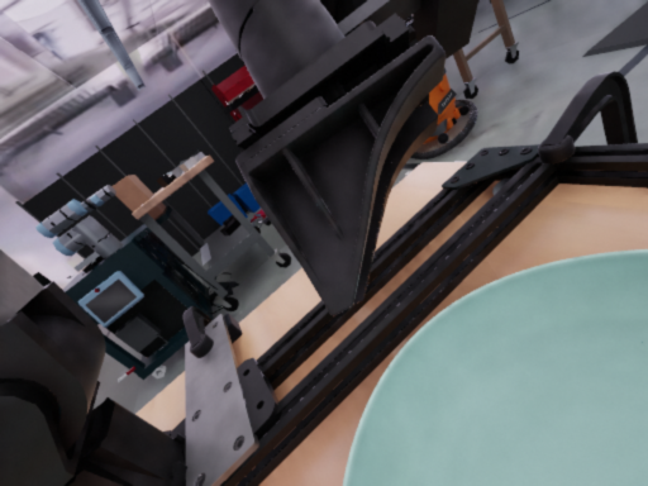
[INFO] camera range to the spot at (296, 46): 15.4cm
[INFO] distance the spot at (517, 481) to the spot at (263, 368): 16.9cm
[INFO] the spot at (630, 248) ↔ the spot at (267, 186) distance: 19.9cm
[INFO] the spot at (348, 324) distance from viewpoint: 25.5cm
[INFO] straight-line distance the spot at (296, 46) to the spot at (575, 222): 20.2cm
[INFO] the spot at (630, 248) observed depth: 17.2cm
